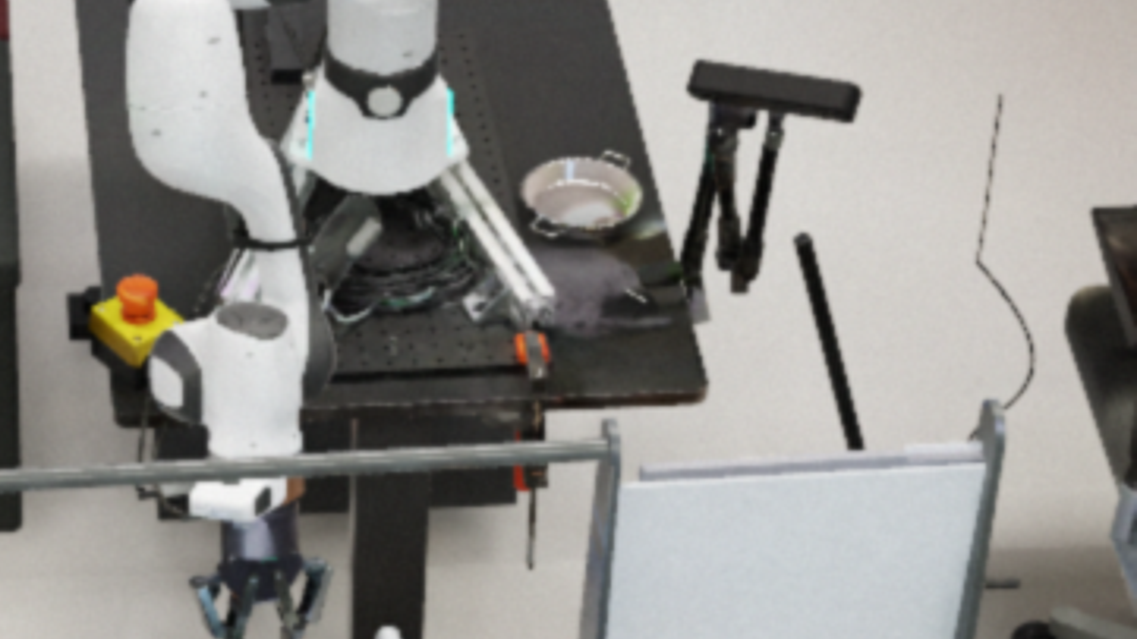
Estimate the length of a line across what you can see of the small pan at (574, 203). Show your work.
Actual span ≈ 12.4 cm
Opposite edges: (526, 205), (642, 189)
Apparent span = √((642 - 526)² + (205 - 189)²) = 117 px
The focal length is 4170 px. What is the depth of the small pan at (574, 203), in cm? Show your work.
Distance = focal length · actual span / apparent span = 4170 · 12.4 / 117 = 441.9 cm
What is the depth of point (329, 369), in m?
3.970
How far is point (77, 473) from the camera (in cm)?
356.0
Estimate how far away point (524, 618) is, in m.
5.079
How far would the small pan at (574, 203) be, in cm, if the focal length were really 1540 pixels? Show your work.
Distance = focal length · actual span / apparent span = 1540 · 12.4 / 117 = 163.2 cm
